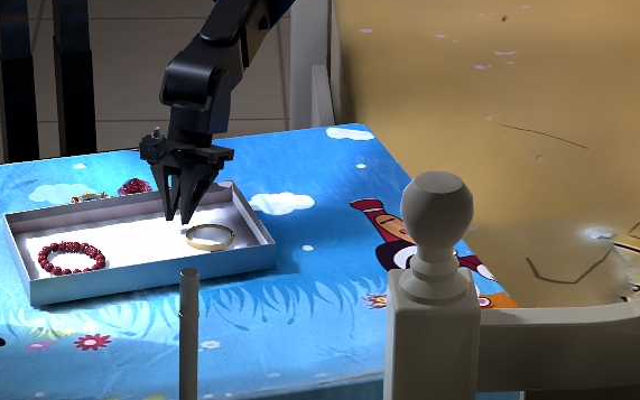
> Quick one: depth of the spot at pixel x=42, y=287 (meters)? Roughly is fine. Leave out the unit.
2.1
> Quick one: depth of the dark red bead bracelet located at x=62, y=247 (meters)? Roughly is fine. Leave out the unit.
2.2
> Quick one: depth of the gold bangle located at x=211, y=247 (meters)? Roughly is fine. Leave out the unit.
2.2
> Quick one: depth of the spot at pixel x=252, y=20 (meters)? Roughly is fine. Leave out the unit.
2.3
